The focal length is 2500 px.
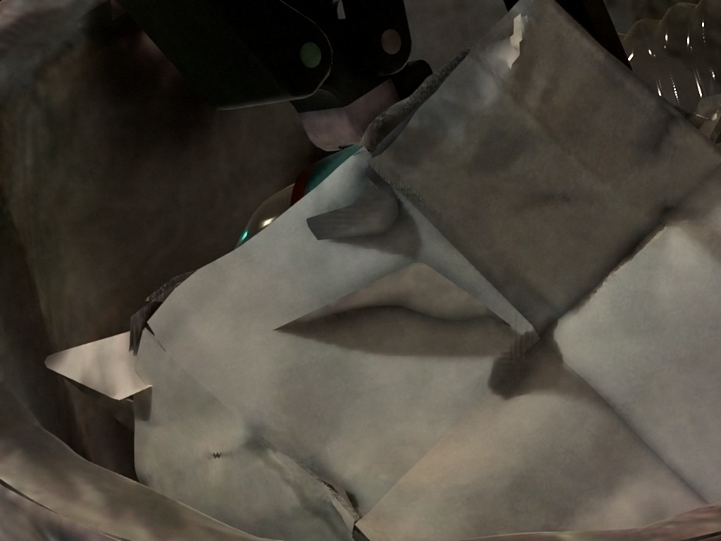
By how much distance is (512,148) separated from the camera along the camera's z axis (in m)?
0.448

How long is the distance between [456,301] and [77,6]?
153 mm

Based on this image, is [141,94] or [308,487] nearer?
[308,487]

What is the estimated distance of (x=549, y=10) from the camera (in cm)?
44.3

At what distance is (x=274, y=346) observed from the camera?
0.453 metres

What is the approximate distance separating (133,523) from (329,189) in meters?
0.081

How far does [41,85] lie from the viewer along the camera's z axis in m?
0.550

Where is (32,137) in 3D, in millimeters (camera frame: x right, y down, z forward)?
(-71, -29, 545)

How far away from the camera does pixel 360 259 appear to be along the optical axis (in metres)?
0.457

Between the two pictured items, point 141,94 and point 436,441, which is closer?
point 436,441

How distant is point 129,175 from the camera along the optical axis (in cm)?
57.2

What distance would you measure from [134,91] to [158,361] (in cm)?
12.5

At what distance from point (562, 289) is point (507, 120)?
3.6cm

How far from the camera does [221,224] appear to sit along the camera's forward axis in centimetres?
59.7

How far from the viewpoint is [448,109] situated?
0.443 metres

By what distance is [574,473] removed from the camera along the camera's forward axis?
0.452 m

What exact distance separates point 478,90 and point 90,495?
9.9 cm

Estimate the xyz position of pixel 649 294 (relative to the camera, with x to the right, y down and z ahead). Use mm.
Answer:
(52, 4, 454)

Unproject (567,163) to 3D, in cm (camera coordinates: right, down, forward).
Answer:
(3.7, -1.9, 45.3)

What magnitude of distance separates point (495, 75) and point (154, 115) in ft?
0.495
